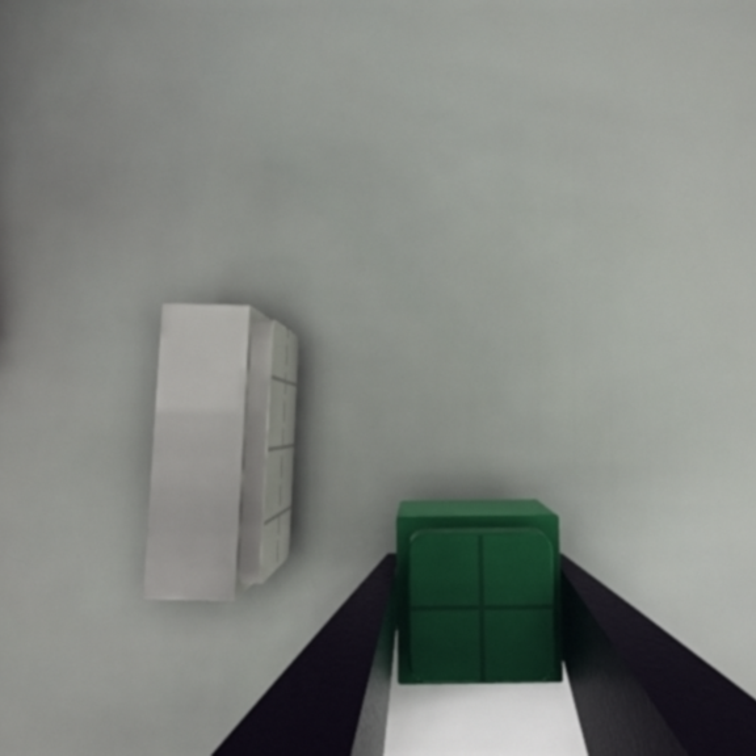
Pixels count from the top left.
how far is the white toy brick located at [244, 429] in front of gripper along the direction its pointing Approx. 1.4 cm.
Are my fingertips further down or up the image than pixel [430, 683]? Up.
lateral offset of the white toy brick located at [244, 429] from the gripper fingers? 4.9 cm to the left.
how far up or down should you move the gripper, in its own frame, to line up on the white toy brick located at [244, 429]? 2.6 cm up.
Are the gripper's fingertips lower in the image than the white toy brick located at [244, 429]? Yes.
